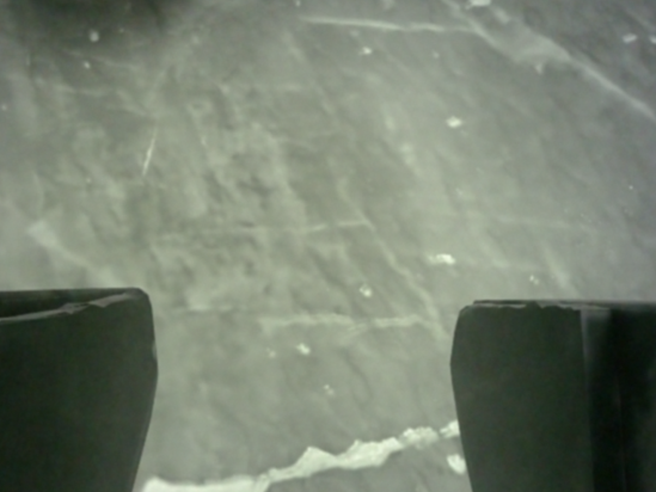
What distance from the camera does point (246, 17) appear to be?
254 mm

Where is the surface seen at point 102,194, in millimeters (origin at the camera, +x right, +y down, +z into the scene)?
(-69, -16, 230)

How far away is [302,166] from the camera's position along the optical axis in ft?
0.78

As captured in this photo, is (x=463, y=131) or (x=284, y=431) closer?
(x=284, y=431)

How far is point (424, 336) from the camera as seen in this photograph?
0.723 ft

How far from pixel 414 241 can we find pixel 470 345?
145 mm

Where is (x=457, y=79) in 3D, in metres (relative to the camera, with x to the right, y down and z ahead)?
(0.043, -0.055, 0.250)

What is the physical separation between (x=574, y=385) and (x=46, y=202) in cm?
20.3

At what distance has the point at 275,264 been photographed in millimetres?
225

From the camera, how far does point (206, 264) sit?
224 millimetres

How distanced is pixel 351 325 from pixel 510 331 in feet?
0.50

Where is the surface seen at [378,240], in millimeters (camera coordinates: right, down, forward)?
(15, -2, 230)

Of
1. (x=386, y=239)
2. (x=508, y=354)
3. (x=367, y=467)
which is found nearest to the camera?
(x=508, y=354)

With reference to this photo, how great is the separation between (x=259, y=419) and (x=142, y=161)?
8.7 centimetres

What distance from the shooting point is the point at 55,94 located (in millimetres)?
240

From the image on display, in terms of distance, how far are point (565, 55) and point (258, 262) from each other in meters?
0.13

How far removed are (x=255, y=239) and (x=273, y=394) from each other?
47 mm

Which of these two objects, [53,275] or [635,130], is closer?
[53,275]

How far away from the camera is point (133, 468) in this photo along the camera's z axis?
3.42 inches

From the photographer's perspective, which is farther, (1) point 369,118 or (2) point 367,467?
(1) point 369,118

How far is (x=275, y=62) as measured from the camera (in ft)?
0.81

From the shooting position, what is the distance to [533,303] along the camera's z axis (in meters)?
0.06

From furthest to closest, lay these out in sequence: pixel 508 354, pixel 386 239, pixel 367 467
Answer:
pixel 386 239 > pixel 367 467 > pixel 508 354
